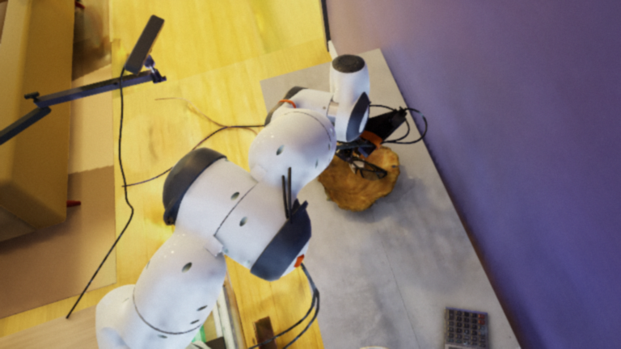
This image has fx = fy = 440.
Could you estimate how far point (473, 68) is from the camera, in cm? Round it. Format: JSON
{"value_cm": 91}
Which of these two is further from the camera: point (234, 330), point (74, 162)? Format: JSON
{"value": "point (74, 162)"}
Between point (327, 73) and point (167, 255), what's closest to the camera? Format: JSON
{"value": "point (167, 255)"}
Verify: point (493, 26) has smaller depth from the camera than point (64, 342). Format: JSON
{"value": true}
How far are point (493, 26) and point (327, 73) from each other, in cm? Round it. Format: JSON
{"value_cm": 81}
